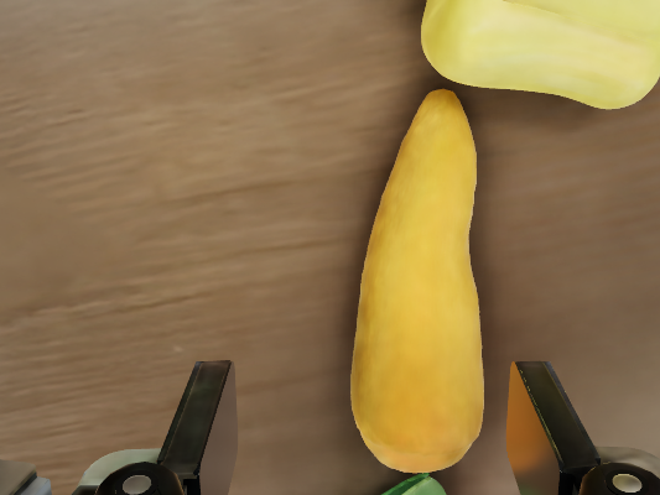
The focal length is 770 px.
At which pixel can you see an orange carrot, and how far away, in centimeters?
(438,337), 21.0 centimeters

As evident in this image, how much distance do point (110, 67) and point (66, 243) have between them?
0.184ft

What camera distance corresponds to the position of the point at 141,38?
0.217 meters

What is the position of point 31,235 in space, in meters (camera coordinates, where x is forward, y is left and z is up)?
(0.237, 0.091, 0.004)

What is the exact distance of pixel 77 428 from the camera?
258mm

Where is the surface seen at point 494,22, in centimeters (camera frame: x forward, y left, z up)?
(17.1, -3.7, 5.0)

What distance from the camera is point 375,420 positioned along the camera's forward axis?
0.215m

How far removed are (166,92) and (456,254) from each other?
9.5 centimetres

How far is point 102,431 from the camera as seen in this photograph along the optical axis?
258 millimetres

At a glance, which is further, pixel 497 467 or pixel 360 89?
pixel 497 467

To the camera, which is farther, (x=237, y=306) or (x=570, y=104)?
(x=237, y=306)

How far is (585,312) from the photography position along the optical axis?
0.237 meters

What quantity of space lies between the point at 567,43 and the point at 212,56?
0.322 feet

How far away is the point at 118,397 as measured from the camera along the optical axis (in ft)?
0.833

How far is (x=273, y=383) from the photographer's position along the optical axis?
0.250 meters

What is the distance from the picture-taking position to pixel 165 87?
0.726 feet

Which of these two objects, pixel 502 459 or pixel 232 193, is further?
pixel 502 459

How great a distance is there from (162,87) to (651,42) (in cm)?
13.1
